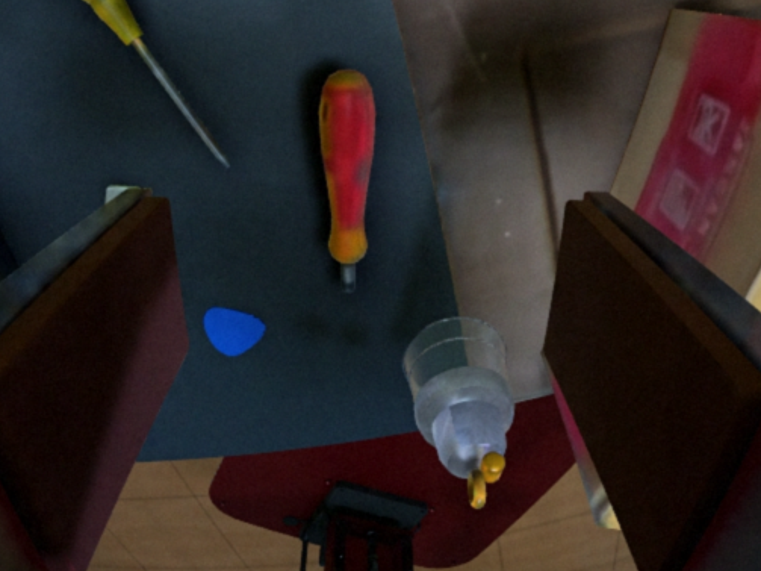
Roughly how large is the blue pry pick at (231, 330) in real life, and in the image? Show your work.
True size ≈ 2.8 cm
Opposite edges: (204, 317), (255, 342)
Apparent size = √((255 - 204)² + (342 - 317)²) = 57 px
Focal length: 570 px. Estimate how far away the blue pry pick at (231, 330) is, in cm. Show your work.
Depth = focal length · true size / apparent size = 570 · 2.8 / 57 = 28.0 cm
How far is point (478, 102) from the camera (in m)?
0.220
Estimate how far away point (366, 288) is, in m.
0.254
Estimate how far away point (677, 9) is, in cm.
19.4
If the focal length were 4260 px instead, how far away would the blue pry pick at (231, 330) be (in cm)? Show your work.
Depth = focal length · true size / apparent size = 4260 · 2.8 / 57 = 209.3 cm
